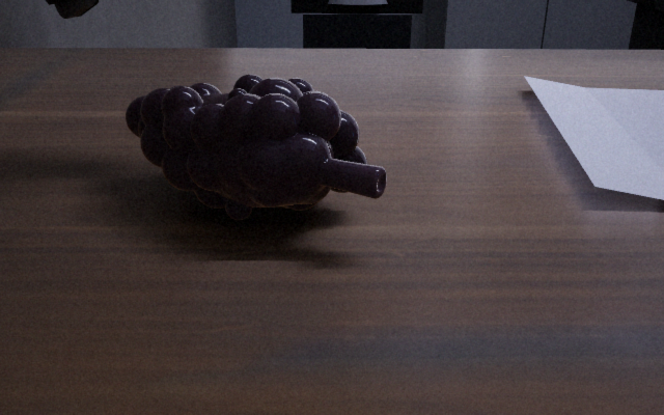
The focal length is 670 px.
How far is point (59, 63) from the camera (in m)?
0.58
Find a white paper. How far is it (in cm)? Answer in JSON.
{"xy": [603, 116], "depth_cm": 43.1}
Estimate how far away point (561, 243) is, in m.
0.28
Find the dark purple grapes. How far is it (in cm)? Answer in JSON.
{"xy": [280, 136], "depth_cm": 26.1}
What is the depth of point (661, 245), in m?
0.28
